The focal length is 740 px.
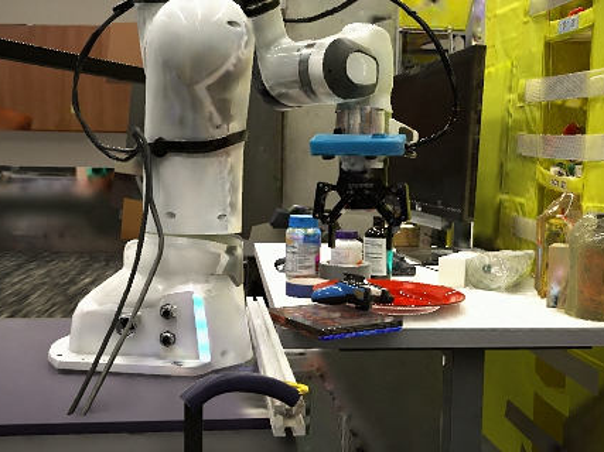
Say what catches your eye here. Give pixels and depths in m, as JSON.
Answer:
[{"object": "dark box", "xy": [348, 318], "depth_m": 1.070}, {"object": "clear container", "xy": [495, 277], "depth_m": 1.413}]

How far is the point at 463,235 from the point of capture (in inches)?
76.21

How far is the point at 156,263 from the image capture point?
73.1 cm

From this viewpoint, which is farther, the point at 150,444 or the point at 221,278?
the point at 221,278

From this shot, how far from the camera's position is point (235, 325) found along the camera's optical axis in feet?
2.633

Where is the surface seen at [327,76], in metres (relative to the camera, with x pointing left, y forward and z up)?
(-0.035, 1.031, 0.207)

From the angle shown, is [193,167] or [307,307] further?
[307,307]

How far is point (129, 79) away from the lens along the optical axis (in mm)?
1267

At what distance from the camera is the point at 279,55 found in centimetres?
109.0

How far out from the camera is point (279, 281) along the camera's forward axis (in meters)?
1.511

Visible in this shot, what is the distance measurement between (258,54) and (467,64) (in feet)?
2.296

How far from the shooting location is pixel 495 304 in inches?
51.13

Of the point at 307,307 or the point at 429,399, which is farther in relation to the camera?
the point at 429,399

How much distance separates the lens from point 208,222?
787 mm

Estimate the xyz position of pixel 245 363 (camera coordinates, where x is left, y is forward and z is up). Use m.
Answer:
(0.062, 0.810, -0.150)

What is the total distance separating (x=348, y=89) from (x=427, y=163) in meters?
0.882

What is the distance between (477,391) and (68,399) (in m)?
0.692

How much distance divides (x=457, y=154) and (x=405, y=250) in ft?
1.403
